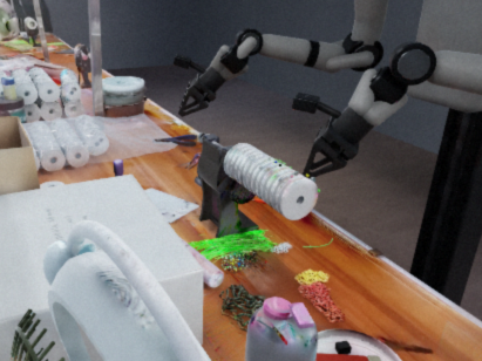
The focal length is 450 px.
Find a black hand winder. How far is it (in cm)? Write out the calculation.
Pixel: (215, 179)
Edges: (201, 137), (232, 234)
Size in the image = √((232 − 201)² + (234 − 137)²) = 102 px
Actual size ≈ 17.9 cm
Distance = focal length × actual size / size in the image = 450 × 17.9 / 102 = 79.0 cm
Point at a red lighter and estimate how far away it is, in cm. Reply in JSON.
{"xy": [359, 360], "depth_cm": 52.1}
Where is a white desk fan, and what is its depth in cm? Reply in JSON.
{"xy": [101, 339], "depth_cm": 24.5}
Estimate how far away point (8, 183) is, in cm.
69.4
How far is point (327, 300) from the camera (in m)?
0.627
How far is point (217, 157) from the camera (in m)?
0.737
